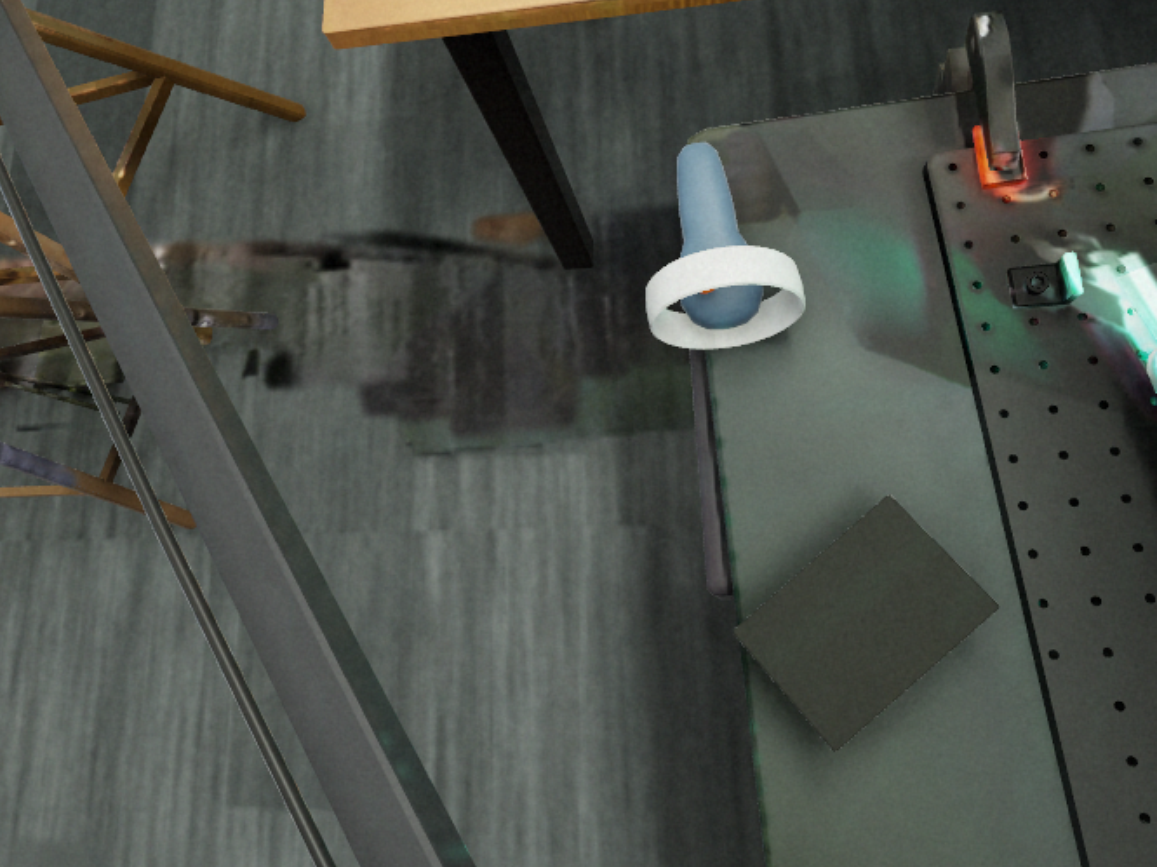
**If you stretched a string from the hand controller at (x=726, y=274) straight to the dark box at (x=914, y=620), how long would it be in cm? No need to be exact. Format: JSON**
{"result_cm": 20}

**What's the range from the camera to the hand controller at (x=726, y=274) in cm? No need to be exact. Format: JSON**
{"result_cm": 54}

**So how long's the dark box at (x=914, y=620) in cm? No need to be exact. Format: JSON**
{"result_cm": 11}

